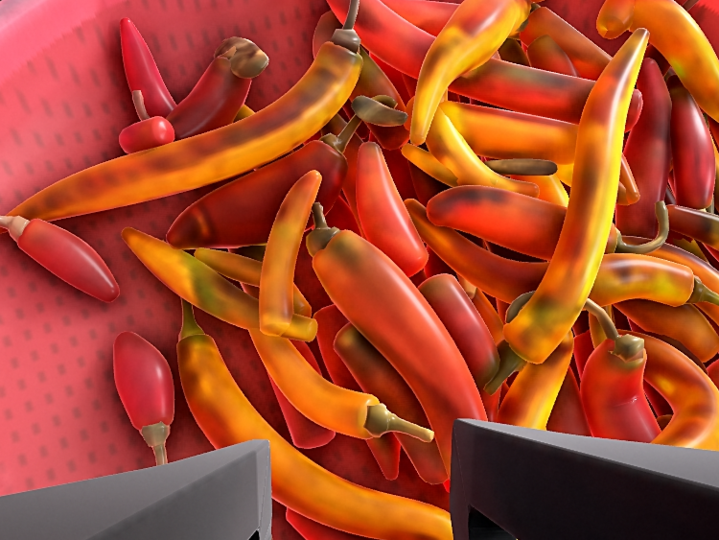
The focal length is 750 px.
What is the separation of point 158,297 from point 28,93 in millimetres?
71

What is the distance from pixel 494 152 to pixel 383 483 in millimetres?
102

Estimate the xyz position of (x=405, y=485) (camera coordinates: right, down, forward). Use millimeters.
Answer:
(13, 60, 207)

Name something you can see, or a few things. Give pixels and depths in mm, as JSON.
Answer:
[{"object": "orange chili", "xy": [318, 502], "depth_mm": 183}, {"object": "red chili", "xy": [133, 358], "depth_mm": 200}]

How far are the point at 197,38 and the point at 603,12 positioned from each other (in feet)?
0.433

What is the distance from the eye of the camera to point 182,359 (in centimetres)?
20.5

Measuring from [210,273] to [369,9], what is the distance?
0.326ft

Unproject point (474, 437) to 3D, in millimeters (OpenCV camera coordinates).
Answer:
(13, 20, 87)

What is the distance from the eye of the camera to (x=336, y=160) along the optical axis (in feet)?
0.710

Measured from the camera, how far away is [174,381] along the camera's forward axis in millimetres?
212

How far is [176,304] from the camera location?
0.221 m

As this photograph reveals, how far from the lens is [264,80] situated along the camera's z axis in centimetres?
25.7

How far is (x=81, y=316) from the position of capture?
0.216 meters

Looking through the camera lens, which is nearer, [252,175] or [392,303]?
[392,303]

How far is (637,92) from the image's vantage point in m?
0.228

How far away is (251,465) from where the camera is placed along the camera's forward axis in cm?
8.4

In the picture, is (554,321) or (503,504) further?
(554,321)

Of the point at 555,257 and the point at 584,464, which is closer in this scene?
the point at 584,464
